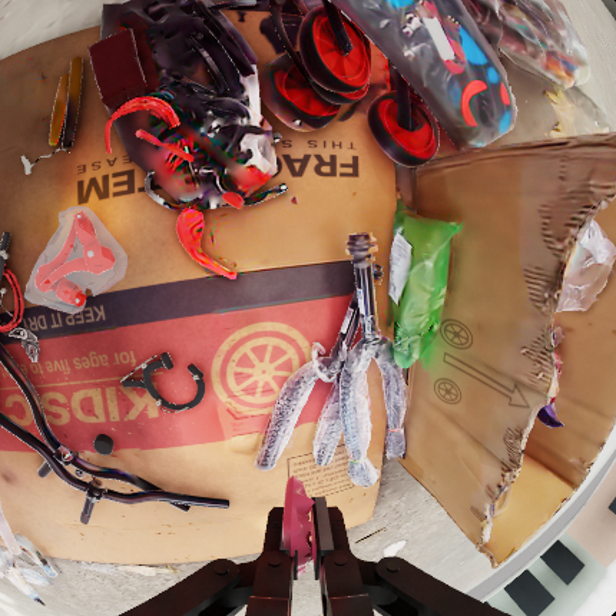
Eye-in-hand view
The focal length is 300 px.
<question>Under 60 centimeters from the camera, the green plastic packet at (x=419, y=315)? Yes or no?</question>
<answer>yes</answer>
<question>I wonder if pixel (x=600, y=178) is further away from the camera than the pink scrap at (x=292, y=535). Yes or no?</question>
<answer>yes</answer>
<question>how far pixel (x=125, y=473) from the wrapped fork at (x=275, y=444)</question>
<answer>Straight line: 28.1 centimeters.</answer>
